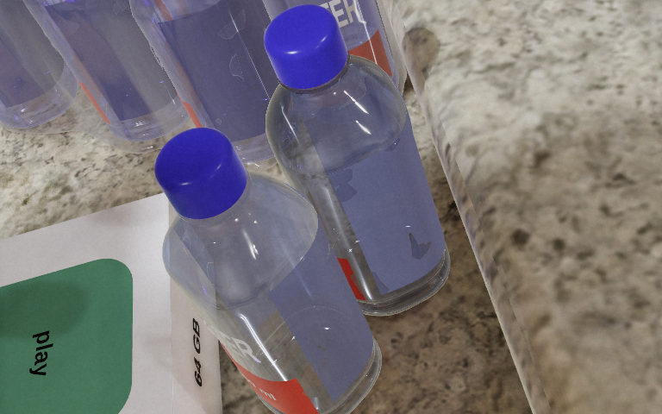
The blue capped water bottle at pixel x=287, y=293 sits 37 centimeters from the camera.
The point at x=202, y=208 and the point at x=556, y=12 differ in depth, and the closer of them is the point at x=202, y=208.
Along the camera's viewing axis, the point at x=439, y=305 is 48 centimeters out.
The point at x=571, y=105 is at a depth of 38 centimeters.
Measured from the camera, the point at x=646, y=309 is 32 centimeters away.
